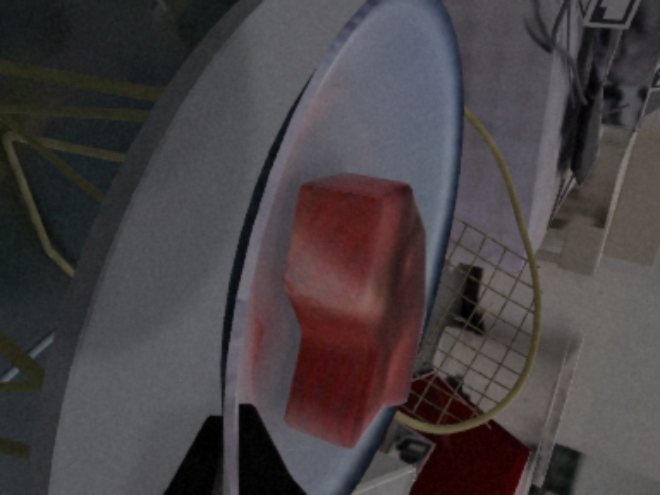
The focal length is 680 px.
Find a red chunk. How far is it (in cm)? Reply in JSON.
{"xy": [353, 298], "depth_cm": 15.9}
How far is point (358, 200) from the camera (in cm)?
15.8
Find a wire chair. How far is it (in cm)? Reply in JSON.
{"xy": [537, 323], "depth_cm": 111.1}
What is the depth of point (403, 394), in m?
0.21
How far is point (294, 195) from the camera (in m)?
0.17
